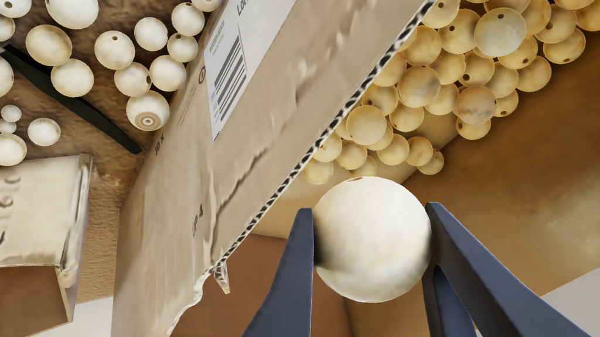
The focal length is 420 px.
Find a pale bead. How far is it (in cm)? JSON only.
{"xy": [370, 120], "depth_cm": 30.0}
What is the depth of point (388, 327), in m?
0.410
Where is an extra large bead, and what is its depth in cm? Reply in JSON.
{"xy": [375, 224], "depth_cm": 9.0}
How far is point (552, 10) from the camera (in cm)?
29.7
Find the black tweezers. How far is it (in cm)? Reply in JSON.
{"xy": [104, 123], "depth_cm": 31.6}
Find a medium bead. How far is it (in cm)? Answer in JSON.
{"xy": [153, 28], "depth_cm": 25.5}
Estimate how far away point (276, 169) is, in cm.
15.0
